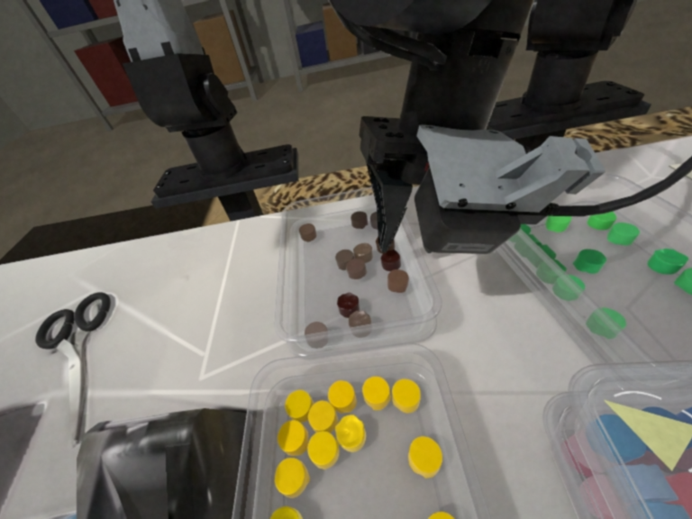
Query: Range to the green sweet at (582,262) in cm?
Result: 25
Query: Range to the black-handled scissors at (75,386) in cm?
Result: 23
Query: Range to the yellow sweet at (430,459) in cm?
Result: 16
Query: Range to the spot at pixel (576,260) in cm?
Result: 25
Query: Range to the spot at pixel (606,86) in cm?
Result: 43
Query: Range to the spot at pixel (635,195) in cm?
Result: 18
